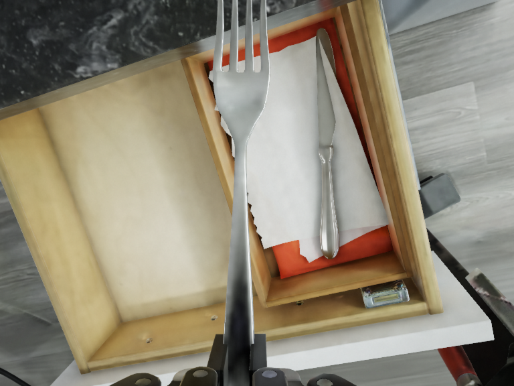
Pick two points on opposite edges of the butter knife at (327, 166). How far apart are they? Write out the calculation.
Physical span ≈ 22.9 cm
Opposite edges: (325, 30), (330, 259)
Span in pixels = √((330 − 325)² + (259 − 30)²) = 229 px
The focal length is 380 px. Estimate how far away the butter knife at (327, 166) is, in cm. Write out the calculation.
Distance = focal length × physical span ÷ span in pixels = 380 × 22.9 ÷ 229 = 38.0 cm
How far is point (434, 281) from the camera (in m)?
0.34
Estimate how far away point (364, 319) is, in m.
0.35
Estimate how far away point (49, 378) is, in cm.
143.4
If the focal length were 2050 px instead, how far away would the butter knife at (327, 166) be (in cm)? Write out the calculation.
Distance = focal length × physical span ÷ span in pixels = 2050 × 22.9 ÷ 229 = 205.0 cm
